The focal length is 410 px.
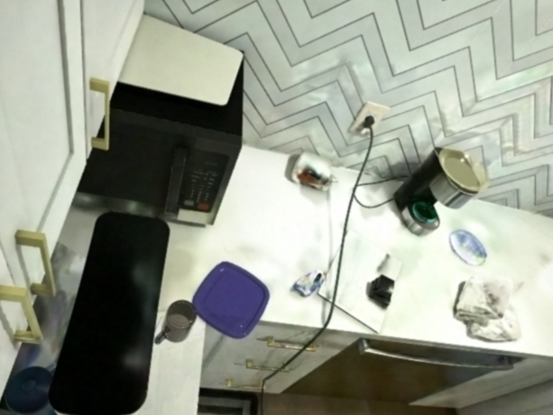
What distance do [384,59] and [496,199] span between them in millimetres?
876

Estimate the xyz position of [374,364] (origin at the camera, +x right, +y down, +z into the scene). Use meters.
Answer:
(0.344, 0.547, 1.445)

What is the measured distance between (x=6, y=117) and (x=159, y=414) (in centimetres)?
71.6

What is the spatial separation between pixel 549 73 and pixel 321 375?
4.120 ft

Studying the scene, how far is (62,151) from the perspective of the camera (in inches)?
23.13

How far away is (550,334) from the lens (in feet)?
4.526

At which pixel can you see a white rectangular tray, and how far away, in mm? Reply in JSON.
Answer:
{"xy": [167, 54], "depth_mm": 981}

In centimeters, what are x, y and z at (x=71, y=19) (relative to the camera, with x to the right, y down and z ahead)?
(-24.4, -22.4, 48.5)

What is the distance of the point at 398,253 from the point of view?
1365 mm

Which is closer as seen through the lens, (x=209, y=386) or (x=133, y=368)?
(x=133, y=368)

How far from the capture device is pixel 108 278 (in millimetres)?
739

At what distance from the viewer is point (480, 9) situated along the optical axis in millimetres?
1057

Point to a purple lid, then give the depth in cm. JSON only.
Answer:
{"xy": [220, 293], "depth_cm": 107.0}

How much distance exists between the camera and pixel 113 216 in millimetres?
813

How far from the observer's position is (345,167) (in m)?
1.524

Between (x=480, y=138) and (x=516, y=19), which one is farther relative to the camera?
(x=480, y=138)

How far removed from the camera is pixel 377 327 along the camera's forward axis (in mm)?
1166

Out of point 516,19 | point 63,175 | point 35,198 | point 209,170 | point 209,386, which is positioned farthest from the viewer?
point 209,386

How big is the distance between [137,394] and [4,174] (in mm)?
422
